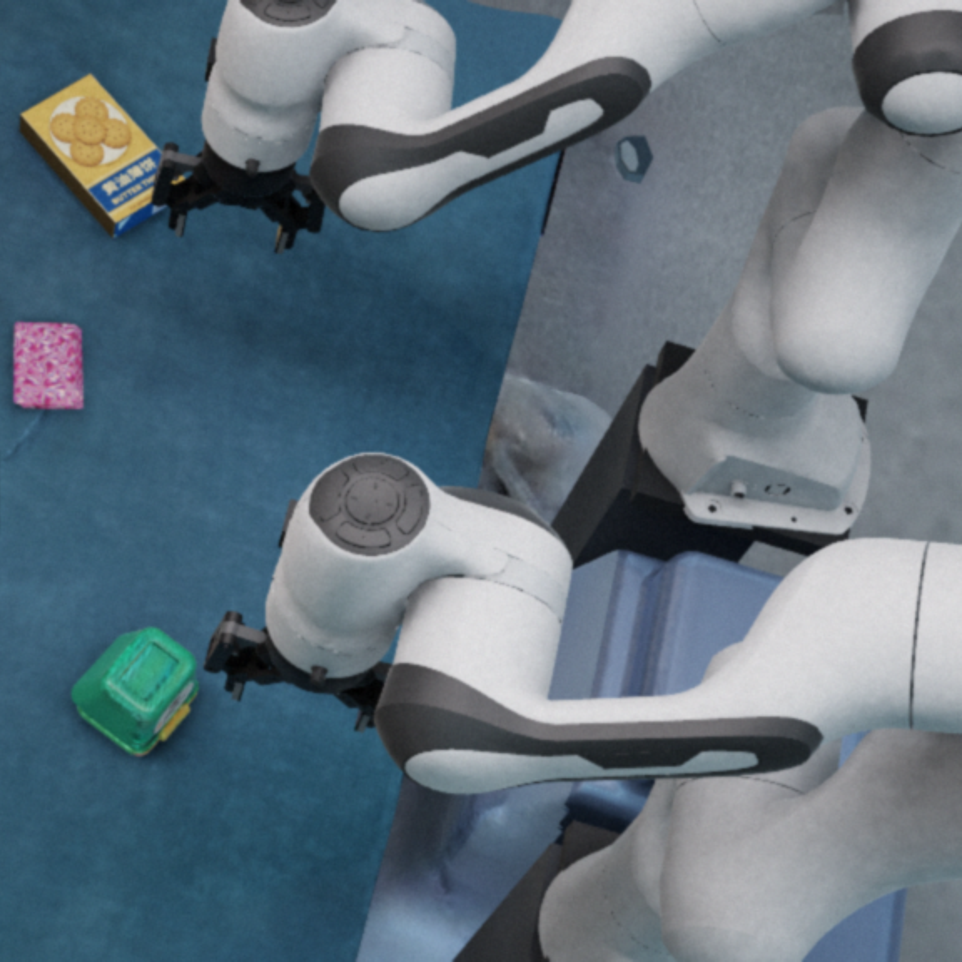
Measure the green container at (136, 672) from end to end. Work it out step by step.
True span ≈ 10.4 cm
Edges: (102, 732), (178, 643)
Apparent span = sqrt((178 - 102)^2 + (732 - 643)^2) = 117 px
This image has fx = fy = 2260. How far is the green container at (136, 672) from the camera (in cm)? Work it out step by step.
Distance from the camera = focal length * true span / apparent span = 2260 * 10.4 / 117 = 200.9 cm
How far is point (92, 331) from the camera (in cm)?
210.4
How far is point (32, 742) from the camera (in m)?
1.917
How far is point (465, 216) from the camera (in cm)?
222.5
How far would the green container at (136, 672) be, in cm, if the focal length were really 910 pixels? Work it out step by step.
Distance from the camera = focal length * true span / apparent span = 910 * 10.4 / 117 = 80.9 cm
